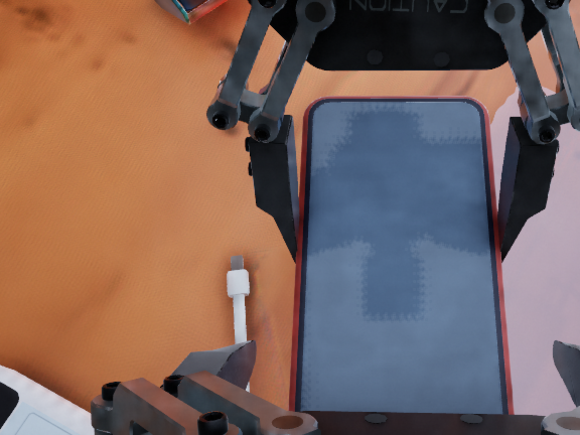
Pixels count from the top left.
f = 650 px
[request] Along the approach vector, what's the offset from the TCP to the surface at x=251, y=83?
[reply] 16.4 cm.
[request] how far ahead of the gripper tips is the surface at x=283, y=389 along its axis
[reply] 7.7 cm.
[request] to point at the surface at x=63, y=358 how must the gripper move in left right and up down
[reply] Left by 16.2 cm, down by 3.6 cm.
[request] Shift the hand to face the surface at x=283, y=389: how much over and up or down?
[reply] Left by 5.4 cm, down by 4.8 cm.
[request] Estimate the sideways and vertical offset of the surface at x=251, y=83 from the gripper's line of sight.
[reply] Left by 8.3 cm, up by 10.5 cm.
[request] How far in front of the tool tip does the surface at x=63, y=358 sit along the gripper's pointing direction, ignoring sideways offset?
[reply] 8.4 cm.
